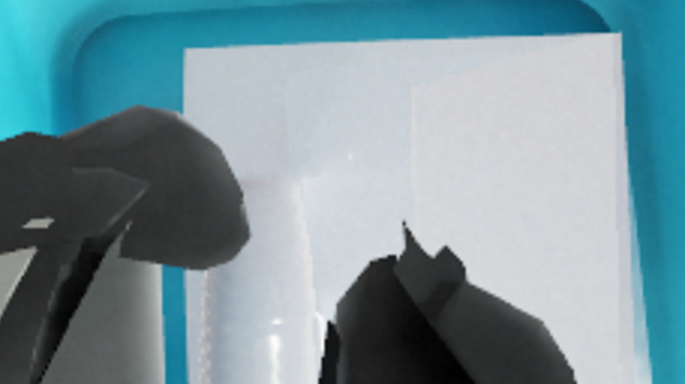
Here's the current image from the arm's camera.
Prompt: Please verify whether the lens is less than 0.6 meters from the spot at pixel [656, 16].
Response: Yes.

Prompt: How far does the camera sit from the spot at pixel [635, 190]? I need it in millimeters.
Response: 261 millimeters.

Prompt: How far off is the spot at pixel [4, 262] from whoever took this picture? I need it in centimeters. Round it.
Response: 7 centimeters.

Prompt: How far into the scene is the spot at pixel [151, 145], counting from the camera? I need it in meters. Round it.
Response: 0.08 meters.

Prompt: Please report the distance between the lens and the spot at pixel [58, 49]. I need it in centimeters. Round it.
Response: 25 centimeters.

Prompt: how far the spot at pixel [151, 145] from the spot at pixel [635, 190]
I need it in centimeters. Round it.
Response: 19 centimeters.

